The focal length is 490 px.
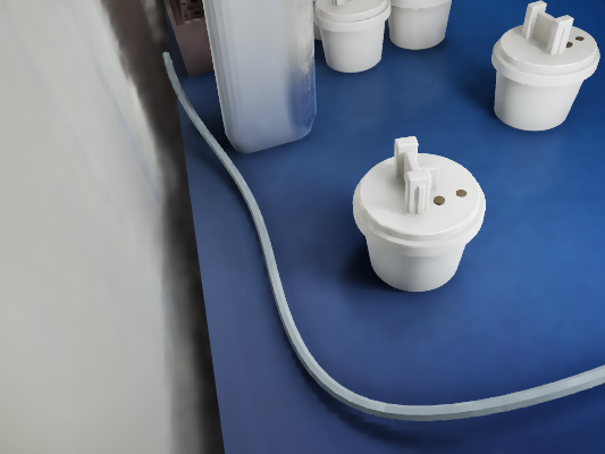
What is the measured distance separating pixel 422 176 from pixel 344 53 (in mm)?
177

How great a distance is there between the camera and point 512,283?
20.2cm

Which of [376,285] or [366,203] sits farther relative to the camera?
[376,285]

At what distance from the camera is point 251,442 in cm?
17.2

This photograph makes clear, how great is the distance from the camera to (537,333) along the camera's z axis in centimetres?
18.6

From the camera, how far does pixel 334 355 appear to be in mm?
190

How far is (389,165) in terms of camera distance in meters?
0.20

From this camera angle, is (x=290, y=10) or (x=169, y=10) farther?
(x=169, y=10)

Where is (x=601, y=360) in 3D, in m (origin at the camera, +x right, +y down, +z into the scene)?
(0.107, 0.048, 0.176)

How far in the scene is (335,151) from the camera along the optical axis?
27.4 cm

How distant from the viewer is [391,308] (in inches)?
7.92

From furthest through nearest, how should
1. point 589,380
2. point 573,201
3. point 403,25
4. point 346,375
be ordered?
point 403,25 > point 573,201 > point 346,375 > point 589,380

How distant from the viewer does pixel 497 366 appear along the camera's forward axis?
0.18 metres

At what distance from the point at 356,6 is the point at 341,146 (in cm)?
9.5

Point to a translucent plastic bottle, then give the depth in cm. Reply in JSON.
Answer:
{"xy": [265, 41], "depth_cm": 24.1}

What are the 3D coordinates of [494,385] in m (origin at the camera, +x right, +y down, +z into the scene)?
(0.068, 0.056, 0.174)

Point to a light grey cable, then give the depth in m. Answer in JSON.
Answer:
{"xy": [565, 385], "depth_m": 0.147}

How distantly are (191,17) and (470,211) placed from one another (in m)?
0.27
